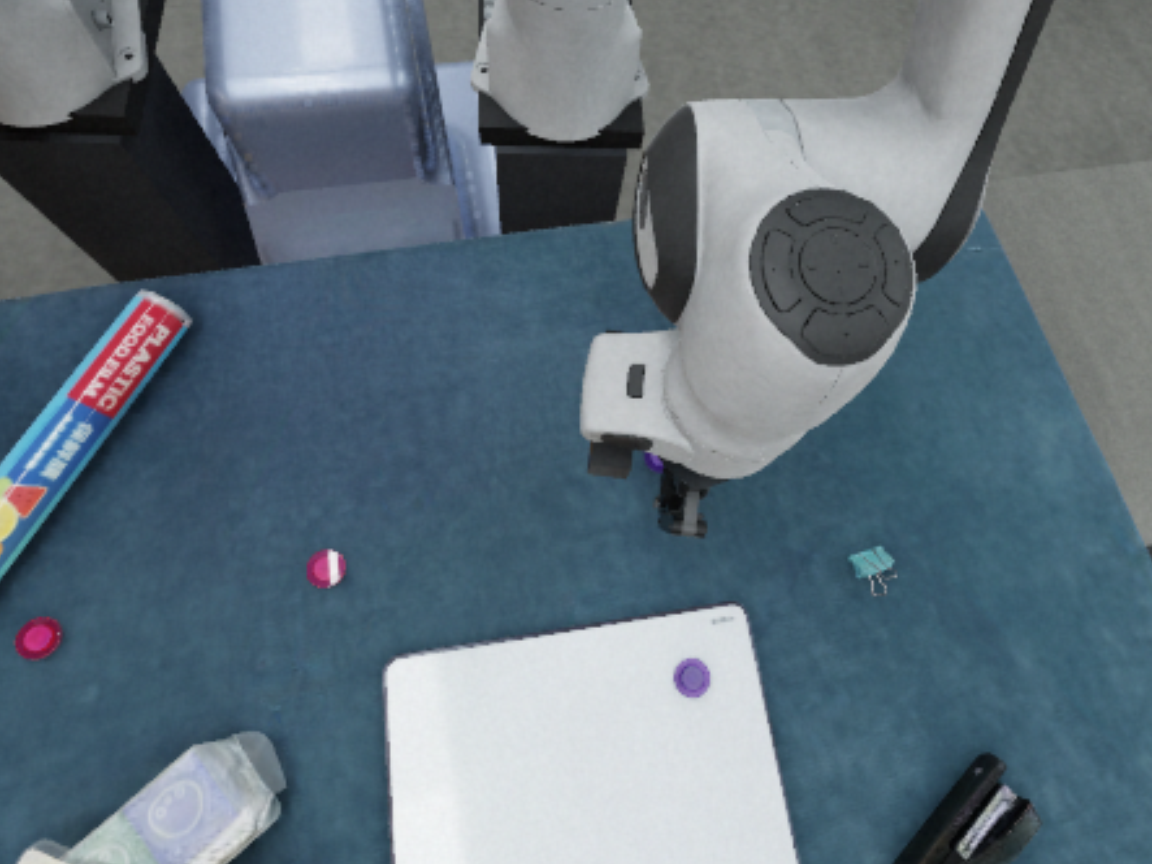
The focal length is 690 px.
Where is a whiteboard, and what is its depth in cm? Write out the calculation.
Pixel: (576, 742)
Endpoints: (390, 832), (777, 751)
Apparent size = √((777 − 390)² + (832 − 751)²) = 395 px
True size ≈ 29.8 cm
Depth = focal length × true size / apparent size = 690 × 29.8 / 395 = 52.1 cm
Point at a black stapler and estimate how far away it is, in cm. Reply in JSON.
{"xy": [968, 828], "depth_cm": 53.2}
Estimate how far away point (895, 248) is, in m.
0.273
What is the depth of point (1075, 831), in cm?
55.9
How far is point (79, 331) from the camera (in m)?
0.600
